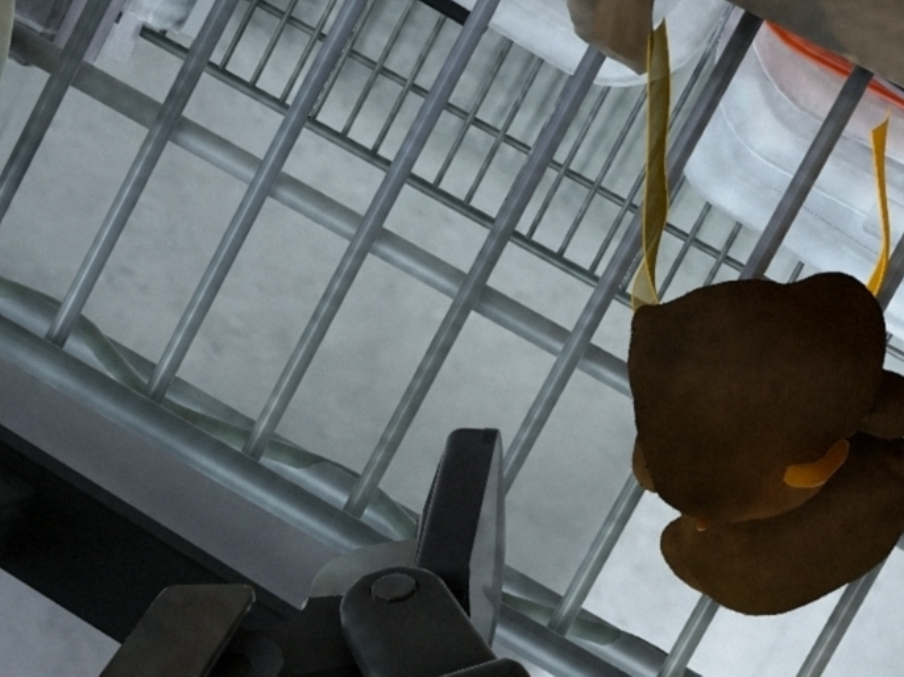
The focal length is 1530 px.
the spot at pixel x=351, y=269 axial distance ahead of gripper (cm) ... 4.9
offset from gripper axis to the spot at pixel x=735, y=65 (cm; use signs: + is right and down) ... [0.2, -4.5]
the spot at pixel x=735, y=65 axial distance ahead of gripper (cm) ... 5.4
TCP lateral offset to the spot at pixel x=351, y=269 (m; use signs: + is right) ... -0.062
